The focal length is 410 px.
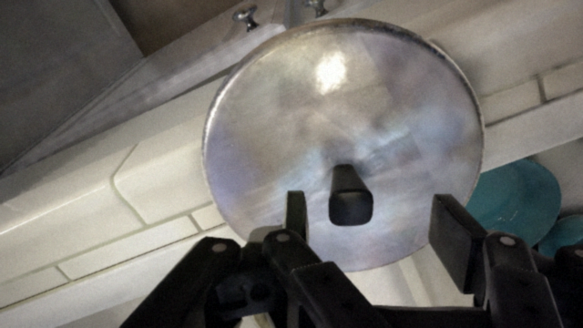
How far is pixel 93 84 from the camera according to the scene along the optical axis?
0.778 metres

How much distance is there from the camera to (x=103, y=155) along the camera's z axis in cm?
36.5

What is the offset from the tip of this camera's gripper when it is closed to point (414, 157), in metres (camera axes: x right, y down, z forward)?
(0.034, -0.023, 0.044)

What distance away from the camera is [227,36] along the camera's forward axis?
0.536 meters

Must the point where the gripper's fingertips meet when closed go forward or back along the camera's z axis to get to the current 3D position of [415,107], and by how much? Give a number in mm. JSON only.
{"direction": "forward", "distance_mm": 31}

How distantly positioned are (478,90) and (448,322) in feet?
0.552

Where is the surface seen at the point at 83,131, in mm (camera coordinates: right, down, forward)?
(-246, -38, 480)

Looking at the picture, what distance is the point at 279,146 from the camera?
21.0 cm

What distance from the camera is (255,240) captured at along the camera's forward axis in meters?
0.130

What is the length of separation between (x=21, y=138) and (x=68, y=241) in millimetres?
383

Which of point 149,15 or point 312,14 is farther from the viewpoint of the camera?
point 149,15

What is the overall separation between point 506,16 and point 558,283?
0.477 feet

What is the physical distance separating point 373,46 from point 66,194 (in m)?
0.215

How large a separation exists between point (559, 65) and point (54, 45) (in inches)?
30.13

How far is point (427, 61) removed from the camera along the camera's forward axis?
0.627 feet

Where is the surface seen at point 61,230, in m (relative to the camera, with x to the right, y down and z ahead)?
(-0.153, 0.044, 0.270)

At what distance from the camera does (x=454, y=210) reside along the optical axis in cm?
14.7

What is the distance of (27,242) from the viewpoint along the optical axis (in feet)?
0.904

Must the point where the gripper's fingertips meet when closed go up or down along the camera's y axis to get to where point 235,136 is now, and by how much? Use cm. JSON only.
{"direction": "up", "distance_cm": 3.4}

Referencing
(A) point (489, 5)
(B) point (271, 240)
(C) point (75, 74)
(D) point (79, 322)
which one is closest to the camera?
(B) point (271, 240)

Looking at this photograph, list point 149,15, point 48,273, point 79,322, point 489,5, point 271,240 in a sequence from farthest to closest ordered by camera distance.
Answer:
point 149,15, point 79,322, point 48,273, point 489,5, point 271,240

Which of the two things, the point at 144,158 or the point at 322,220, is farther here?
the point at 144,158

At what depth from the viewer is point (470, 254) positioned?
130mm

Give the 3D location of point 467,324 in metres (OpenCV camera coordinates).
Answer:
(0.039, 0.036, 0.090)

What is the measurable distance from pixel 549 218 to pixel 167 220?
42.6cm

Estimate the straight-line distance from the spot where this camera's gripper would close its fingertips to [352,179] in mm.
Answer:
28

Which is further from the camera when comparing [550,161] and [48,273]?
[550,161]
